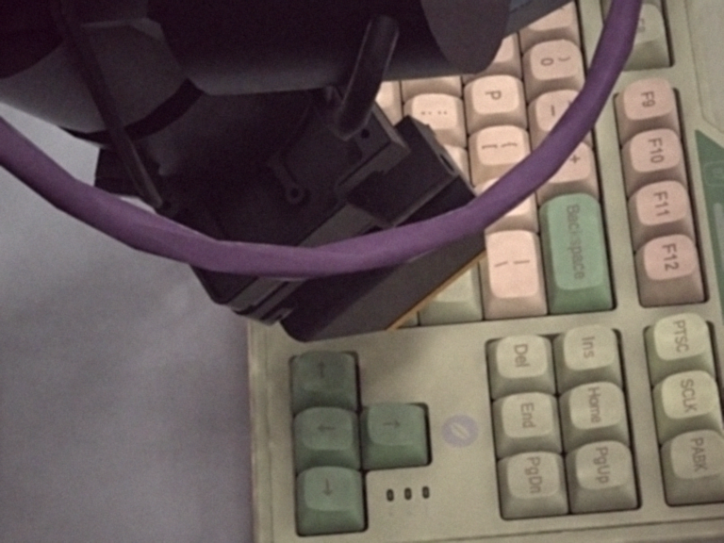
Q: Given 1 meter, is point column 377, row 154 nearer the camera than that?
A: yes
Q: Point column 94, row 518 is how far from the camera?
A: 0.727 meters
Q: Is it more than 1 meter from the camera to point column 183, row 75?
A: no
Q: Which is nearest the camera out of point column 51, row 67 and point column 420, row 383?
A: point column 51, row 67
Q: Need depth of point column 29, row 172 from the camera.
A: 0.450 meters
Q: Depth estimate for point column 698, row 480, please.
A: 0.690 meters
